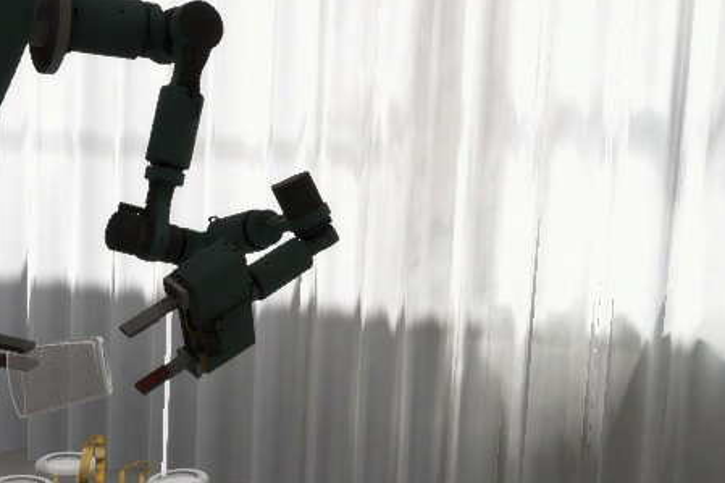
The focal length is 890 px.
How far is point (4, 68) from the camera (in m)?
1.206
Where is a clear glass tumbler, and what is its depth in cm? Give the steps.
Location: (44, 370)
Edges: (10, 386), (109, 362)
Span in pixels = √((109 − 10)² + (386 − 362)²) = 102 px
Real span ≈ 11.4 cm
Distance from the camera = focal length × real span / span in pixels = 890 × 11.4 / 102 = 99.5 cm
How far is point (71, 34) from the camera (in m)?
1.252
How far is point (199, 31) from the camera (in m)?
1.309
